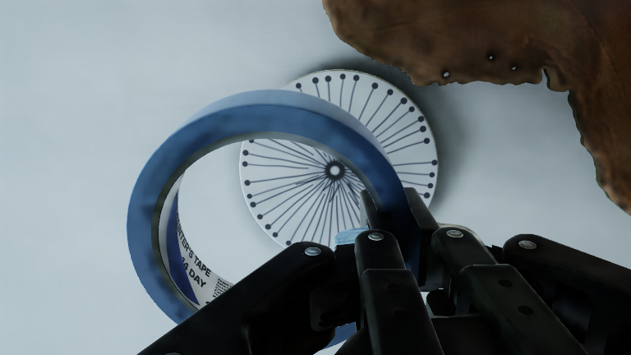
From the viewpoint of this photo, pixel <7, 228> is 0.255 metres away.
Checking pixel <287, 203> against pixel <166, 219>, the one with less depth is pixel <166, 219>.
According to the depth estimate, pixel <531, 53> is 0.177 metres from the camera.
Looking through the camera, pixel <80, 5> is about 0.224 metres away.
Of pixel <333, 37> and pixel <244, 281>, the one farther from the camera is pixel <333, 37>.
